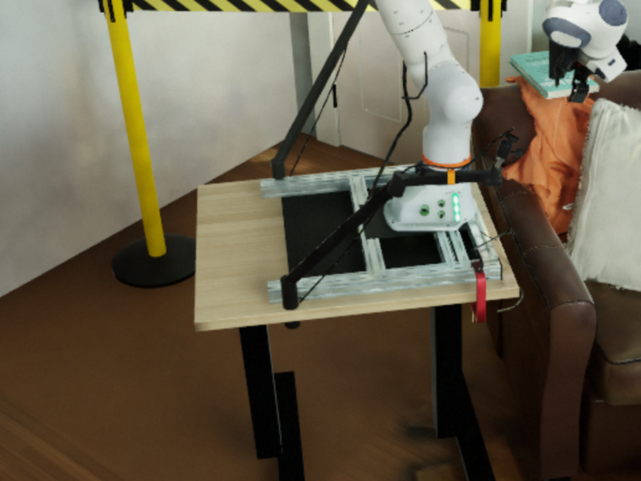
Guess how far the barrier stanchion post at (489, 24) is from the lens. In m, please. -> 3.37 m or so.
Guess how far the spot at pixel (79, 78) is from the lens. In m, please. -> 3.91 m or so.
Guess how far the spot at pixel (58, 132) is from the lens. In m, please. -> 3.91 m or so.
Guess how far the spot at pixel (128, 73) is from the lens. In m, please. -> 3.65 m or so.
Guess how far the spot at pixel (194, 430) is from the lens. In m, please. -> 3.28 m or so.
Guess how far the spot at pixel (501, 197) is from the lens. In m, please. -> 3.01 m or so.
Let me check the distance from the spot at pixel (53, 76) to the barrier stanchion post at (489, 24). In m, please. -> Just about 1.49 m.
What's the depth of the spot at pixel (251, 34) in this frame (m)? -> The depth is 4.48 m.
